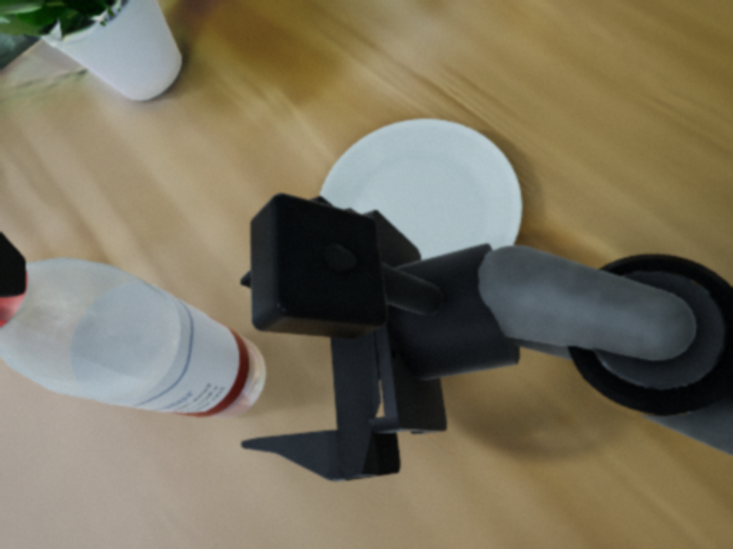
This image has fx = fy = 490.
range point column 322, row 228 to the water bottle near column 142, row 343 ... 11.1 cm
camera-to-point column 264, row 305 distance ... 14.8 cm
depth of the water bottle near column 142, row 343 ... 21.4 cm
point column 264, row 305 → point column 390, row 393 length ... 7.7 cm
farther from camera (point column 219, row 369 vs point column 322, row 228) ... point column 219, row 369
